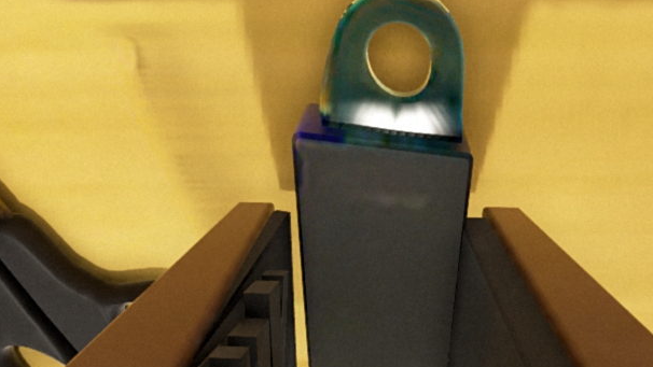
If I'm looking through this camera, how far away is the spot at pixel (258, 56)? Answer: 8.5 centimetres
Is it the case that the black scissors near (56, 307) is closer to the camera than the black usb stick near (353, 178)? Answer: no
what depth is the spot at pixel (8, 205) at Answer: 10.1 centimetres
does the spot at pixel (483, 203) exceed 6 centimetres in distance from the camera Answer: yes
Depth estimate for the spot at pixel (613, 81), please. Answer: 8.1 centimetres
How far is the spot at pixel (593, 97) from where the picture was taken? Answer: 8.3 centimetres
